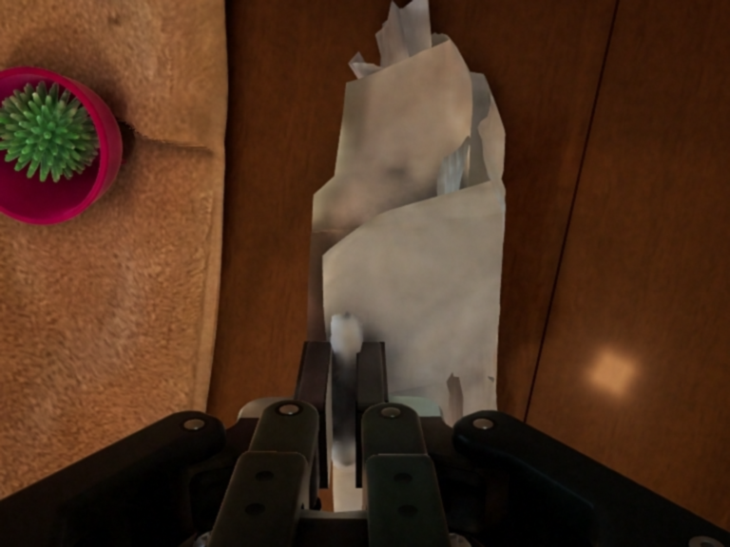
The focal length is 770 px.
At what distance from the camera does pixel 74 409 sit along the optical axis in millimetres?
351

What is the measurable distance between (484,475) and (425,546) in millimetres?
40

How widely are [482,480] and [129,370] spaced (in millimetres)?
231

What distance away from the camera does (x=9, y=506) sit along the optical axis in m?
0.125

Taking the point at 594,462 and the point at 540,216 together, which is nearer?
the point at 594,462

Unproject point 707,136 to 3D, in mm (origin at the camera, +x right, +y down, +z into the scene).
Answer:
(130, -52, 290)

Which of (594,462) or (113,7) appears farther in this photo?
(113,7)

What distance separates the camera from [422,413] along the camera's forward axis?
6.56 inches

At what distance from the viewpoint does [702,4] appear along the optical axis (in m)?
0.280

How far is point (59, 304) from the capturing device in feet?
1.126

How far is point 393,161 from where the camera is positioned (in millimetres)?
202

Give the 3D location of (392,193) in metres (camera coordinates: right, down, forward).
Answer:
(0.007, -0.022, 0.206)

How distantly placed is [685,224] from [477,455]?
19.3 centimetres

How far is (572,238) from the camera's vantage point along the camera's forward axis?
30.7 centimetres

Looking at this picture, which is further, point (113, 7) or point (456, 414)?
point (113, 7)

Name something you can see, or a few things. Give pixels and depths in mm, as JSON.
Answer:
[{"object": "green spiky ball", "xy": [37, 132], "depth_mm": 286}]

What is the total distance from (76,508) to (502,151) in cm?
19.2

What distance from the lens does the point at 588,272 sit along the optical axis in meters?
0.309
